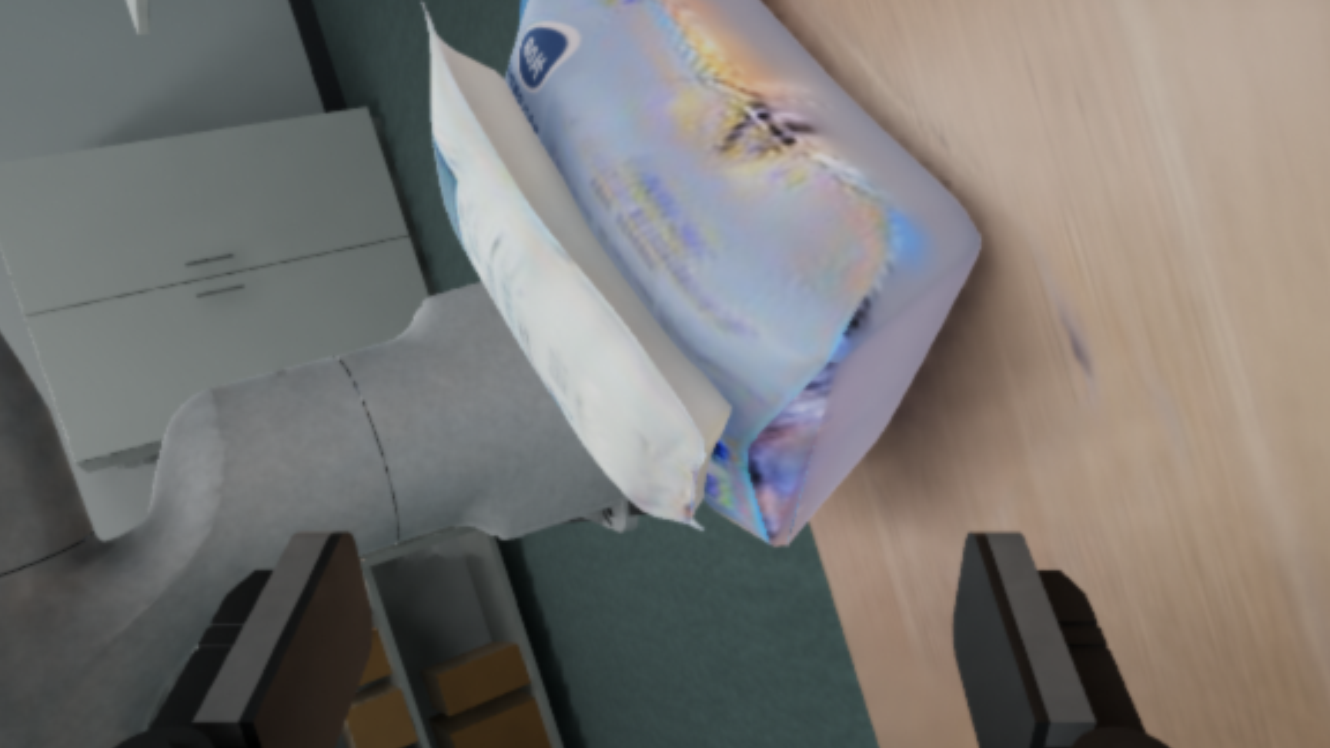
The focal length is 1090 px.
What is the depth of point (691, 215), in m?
0.34
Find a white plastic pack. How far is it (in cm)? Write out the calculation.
Pixel: (633, 419)
Endpoints: (431, 100), (704, 493)
Size in the image = sqrt((704 - 431)^2 + (493 - 100)^2) = 479 px
Actual size: about 16.0 cm
Distance from the camera = focal length * actual size / size in the image = 1090 * 16.0 / 479 = 36.4 cm
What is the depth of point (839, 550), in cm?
49.1
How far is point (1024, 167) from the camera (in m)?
0.33
